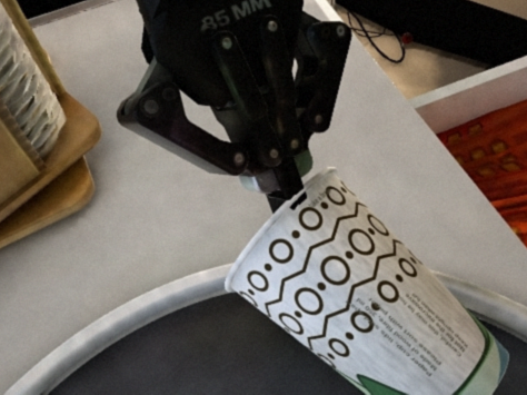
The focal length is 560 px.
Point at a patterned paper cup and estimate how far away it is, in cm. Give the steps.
Pixel: (330, 307)
Endpoints: (322, 360), (424, 264)
Apparent size = √((424 − 322)² + (360 − 264)²) = 140 px
Physical size ≈ 6.9 cm
Distance from the camera = focal length × physical size / apparent size = 560 × 6.9 / 140 = 27.6 cm
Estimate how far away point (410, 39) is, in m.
1.735
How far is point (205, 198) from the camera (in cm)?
43.3
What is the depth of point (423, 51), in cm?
172.1
